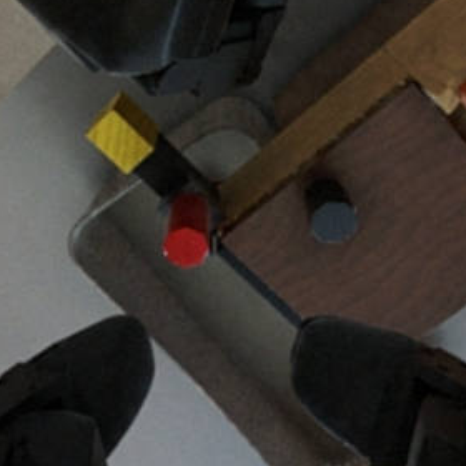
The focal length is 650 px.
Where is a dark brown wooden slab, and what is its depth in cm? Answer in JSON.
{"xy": [405, 172], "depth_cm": 21.4}
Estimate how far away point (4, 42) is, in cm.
107.4
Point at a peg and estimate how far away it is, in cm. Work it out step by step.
Location: (183, 243)
Edges: (164, 230), (209, 230)
Size in pixels = 209 - 164 = 45 px
Actual size ≈ 1.5 cm
Distance = focal length * actual size / size in pixels = 650 * 1.5 / 45 = 21.7 cm
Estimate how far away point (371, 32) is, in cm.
27.7
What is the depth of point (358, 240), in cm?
22.4
